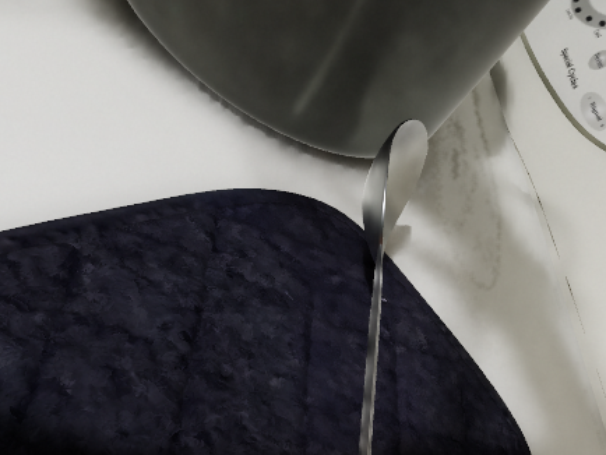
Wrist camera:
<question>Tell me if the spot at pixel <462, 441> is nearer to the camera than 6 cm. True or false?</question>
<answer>false</answer>
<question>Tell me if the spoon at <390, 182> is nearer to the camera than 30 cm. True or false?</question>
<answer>true</answer>
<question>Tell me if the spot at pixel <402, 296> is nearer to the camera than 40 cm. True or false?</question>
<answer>true</answer>
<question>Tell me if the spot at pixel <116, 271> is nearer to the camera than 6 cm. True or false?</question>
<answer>false</answer>
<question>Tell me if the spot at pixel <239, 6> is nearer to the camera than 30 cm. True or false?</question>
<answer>true</answer>
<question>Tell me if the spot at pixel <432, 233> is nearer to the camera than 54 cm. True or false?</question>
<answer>true</answer>
